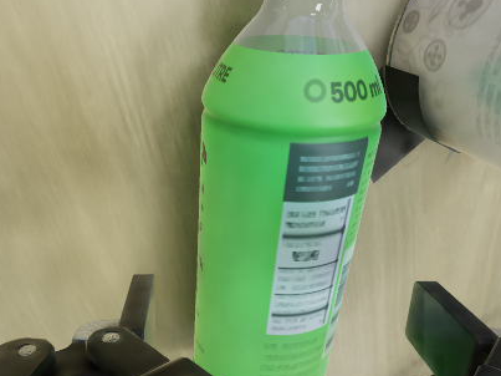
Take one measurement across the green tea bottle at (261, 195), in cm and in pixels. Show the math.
Real size: about 6.1 cm
Opposite edges: (199, 193), (365, 199)
Apparent size = sqrt((365 - 199)^2 + (199 - 193)^2) = 166 px
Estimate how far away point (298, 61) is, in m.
0.14
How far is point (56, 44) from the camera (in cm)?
17.5
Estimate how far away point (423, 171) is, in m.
0.25
